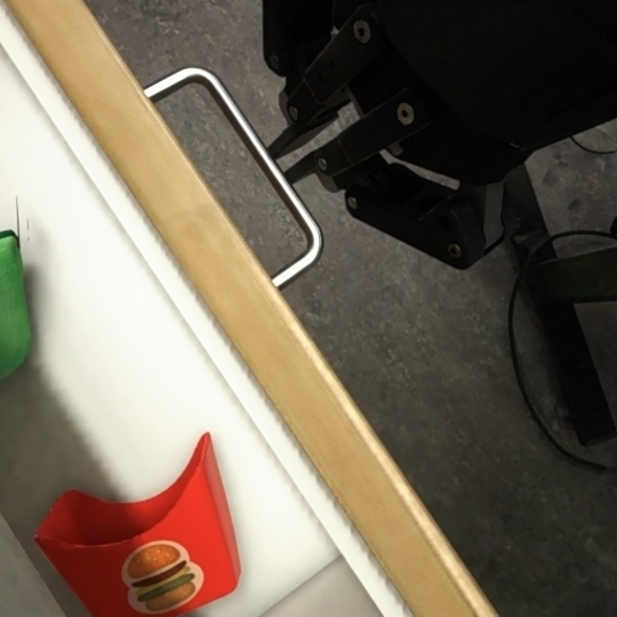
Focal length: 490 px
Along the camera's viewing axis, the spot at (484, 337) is 39 inches out.
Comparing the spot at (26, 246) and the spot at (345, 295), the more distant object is the spot at (345, 295).
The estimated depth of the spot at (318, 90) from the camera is 6 inches.
